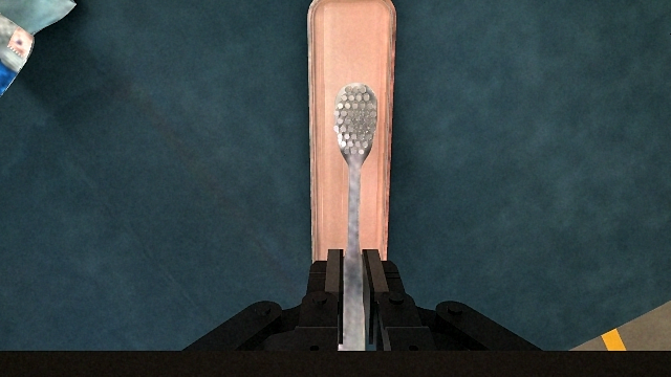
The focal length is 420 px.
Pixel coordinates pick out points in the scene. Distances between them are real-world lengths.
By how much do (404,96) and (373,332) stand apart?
0.158 metres

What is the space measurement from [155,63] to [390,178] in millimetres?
163

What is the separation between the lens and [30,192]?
0.919 feet

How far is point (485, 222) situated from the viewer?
28.8 cm

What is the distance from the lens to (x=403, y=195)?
28.2 centimetres

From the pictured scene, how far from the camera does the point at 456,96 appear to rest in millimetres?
262

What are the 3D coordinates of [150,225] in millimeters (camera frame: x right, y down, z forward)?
(-127, 26, 288)

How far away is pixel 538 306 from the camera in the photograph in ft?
1.014

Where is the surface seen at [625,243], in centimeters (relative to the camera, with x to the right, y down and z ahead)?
(20.3, 3.8, 29.3)

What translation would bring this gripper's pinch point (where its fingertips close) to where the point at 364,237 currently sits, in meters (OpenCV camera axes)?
(0.011, -0.007, 0.088)

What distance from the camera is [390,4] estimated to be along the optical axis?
23.9cm

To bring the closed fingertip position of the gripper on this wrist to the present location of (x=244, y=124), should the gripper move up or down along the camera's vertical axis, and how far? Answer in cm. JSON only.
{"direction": "up", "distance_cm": 7.9}

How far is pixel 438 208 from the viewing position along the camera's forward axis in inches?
11.22

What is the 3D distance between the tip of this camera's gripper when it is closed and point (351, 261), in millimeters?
8

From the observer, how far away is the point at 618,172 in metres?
0.277

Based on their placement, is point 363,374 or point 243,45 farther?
point 243,45

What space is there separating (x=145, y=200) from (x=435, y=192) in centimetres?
19.5

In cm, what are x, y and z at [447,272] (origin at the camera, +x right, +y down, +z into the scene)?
(8.0, 6.0, 30.0)

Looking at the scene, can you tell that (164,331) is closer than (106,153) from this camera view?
No

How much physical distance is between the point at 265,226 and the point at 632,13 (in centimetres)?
26.1

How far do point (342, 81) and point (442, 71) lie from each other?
6.6cm

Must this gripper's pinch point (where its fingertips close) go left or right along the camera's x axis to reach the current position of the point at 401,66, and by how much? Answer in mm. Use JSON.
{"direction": "right", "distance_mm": 32}

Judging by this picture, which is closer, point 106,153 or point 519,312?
point 106,153

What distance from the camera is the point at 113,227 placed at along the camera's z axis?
11.35 inches

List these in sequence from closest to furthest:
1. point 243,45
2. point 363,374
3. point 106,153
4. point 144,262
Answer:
1. point 363,374
2. point 243,45
3. point 106,153
4. point 144,262

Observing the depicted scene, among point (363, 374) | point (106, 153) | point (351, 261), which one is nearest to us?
point (363, 374)

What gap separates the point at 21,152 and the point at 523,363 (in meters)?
0.331
